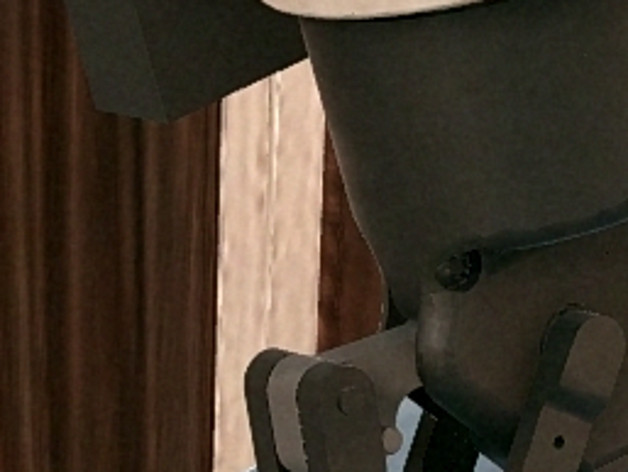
1. How far away from the viewer does pixel [42, 11] sit?
1841 millimetres.
2. How far away does pixel [487, 130] sit from the point where this was shot?
977 millimetres.
3. Compute the depth of pixel [196, 121] in camera coordinates.
1978 millimetres.
4. What's the camera depth reading for pixel [355, 446]?
985 millimetres.
5. closest to cam between pixel [228, 468] and pixel [499, 111]?
Pixel [499, 111].
6. how far away is pixel [419, 456] from the camera in this shot
1025 millimetres.
7. Checking: how far is pixel [499, 111] from pixel [42, 11]?
876 millimetres.
